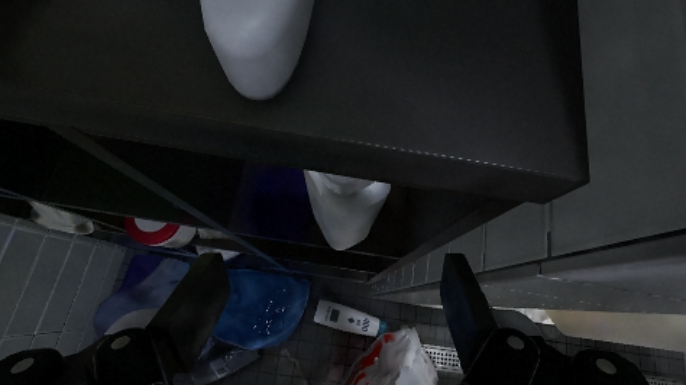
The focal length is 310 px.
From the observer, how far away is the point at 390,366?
0.74 meters

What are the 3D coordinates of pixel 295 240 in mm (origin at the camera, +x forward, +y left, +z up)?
(412, 61, -67)

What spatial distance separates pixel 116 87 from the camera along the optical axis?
0.14 metres

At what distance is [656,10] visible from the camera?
0.12 metres

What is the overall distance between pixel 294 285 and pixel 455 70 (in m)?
0.84

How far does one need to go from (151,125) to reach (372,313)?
0.93 meters

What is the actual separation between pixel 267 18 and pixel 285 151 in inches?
2.23

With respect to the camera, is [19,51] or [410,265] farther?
[410,265]

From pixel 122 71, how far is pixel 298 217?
0.978 feet

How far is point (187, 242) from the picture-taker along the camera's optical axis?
63.6 centimetres

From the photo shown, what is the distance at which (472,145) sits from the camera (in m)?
0.13

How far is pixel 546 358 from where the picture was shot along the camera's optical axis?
0.07 m

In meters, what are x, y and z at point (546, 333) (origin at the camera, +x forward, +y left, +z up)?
(0.936, -0.675, -0.469)

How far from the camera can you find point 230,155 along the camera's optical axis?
177mm

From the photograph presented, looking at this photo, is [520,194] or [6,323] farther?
[6,323]

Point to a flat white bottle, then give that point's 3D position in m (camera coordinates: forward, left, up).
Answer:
(343,314), at (0.912, -0.005, -0.378)

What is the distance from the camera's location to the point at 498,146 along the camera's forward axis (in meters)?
0.13

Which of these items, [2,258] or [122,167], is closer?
[122,167]
